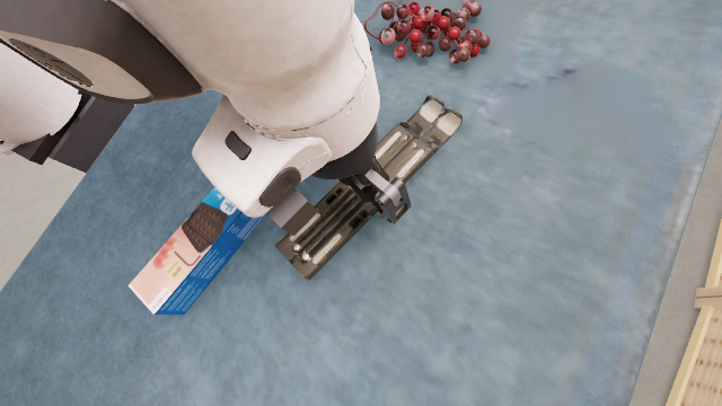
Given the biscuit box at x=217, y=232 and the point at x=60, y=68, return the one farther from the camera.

Of the pair the biscuit box at x=217, y=232 and the point at x=60, y=68, the one farther out is the biscuit box at x=217, y=232.

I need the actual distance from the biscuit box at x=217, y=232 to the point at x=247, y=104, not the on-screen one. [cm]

The Euclidean distance from the biscuit box at x=217, y=232 to the point at x=247, y=104 measures 24.0 cm.

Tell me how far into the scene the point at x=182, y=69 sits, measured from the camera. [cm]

Seen from the camera, the point at x=182, y=69 lies at a depth of 15.6 cm.

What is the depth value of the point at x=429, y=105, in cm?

The point at x=429, y=105 lies at roughly 42.3 cm from the camera.

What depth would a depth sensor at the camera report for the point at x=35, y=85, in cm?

The picture puts the point at x=35, y=85 at a depth of 48.5 cm.

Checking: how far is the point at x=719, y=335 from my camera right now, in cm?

The estimated depth of the point at x=719, y=335 from the camera is 81.3 cm.

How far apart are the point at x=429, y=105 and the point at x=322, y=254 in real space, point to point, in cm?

The direct distance between the point at x=429, y=105 and the point at x=322, y=254 works out to 22.1 cm.

